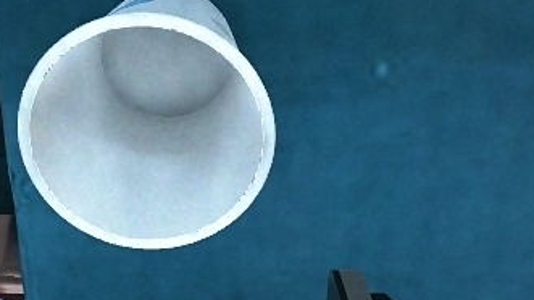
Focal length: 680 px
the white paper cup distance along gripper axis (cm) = 11.4
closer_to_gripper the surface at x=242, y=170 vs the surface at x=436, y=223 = surface at x=242, y=170
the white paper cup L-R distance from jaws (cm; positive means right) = +0.2
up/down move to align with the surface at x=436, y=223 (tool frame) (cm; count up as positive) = -5.3
